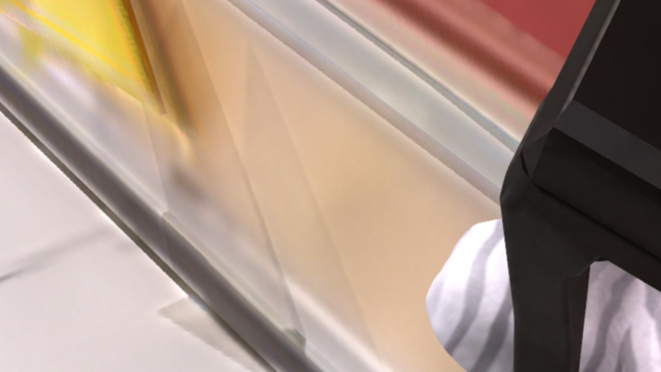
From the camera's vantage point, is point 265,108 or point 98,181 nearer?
point 265,108

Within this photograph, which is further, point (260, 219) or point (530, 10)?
point (260, 219)

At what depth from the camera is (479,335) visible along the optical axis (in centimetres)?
35.0

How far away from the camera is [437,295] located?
0.357 metres

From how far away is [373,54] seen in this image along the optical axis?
2.329ft

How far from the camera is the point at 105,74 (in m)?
0.807

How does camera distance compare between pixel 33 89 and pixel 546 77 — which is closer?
pixel 546 77

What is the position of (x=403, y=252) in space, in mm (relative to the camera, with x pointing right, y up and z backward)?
(26, -23, -745)

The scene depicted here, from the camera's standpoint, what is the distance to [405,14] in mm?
678

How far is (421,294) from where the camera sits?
74.3 centimetres

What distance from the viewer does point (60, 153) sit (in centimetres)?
98.8

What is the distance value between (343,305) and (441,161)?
0.114m

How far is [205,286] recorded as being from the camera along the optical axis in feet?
2.926

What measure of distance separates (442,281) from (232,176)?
494 millimetres

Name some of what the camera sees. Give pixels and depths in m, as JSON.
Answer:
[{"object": "yellow folded price card", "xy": [63, 2], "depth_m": 0.817}]

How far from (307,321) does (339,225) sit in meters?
0.064

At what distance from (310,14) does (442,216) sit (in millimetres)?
87

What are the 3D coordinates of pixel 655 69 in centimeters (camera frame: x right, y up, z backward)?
(4.1, 1.5, -27.0)
